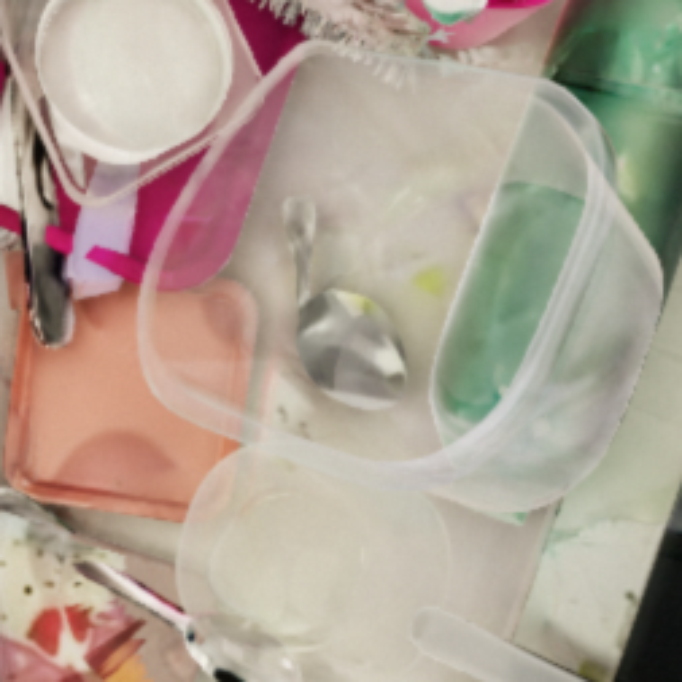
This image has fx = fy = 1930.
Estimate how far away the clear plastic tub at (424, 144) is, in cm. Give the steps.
Actual span ≈ 18.5 cm
Edges: (183, 191), (649, 346)
Span in the image = √((649 - 183)² + (346 - 191)²) = 491 px
Depth = focal length × actual span / span in the image = 1930 × 18.5 / 491 = 72.7 cm
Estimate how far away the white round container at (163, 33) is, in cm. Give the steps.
Actual span ≈ 6.9 cm
Edges: (49, 98), (220, 12)
Span in the image = √((220 - 49)² + (98 - 12)²) = 191 px
Depth = focal length × actual span / span in the image = 1930 × 6.9 / 191 = 69.7 cm
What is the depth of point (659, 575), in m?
0.742
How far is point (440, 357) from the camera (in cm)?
72.3
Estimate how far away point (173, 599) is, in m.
0.733
